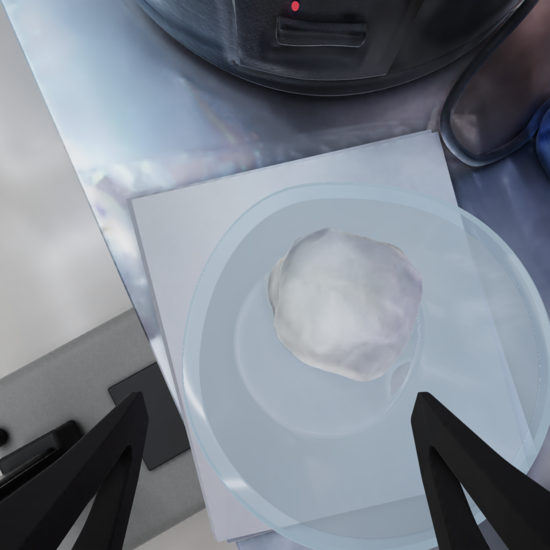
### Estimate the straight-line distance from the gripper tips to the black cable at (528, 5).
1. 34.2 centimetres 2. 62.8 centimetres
1.

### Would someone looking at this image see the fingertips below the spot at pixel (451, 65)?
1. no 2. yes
2.

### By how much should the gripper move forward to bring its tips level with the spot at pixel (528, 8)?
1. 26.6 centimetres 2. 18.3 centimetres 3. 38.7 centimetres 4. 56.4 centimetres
1.

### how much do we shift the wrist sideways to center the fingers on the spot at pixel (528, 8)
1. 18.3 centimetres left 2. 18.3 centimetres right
2.

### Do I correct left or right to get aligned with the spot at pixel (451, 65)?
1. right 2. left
1.

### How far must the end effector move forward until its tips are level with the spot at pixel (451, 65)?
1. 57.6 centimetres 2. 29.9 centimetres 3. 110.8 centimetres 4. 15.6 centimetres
2.

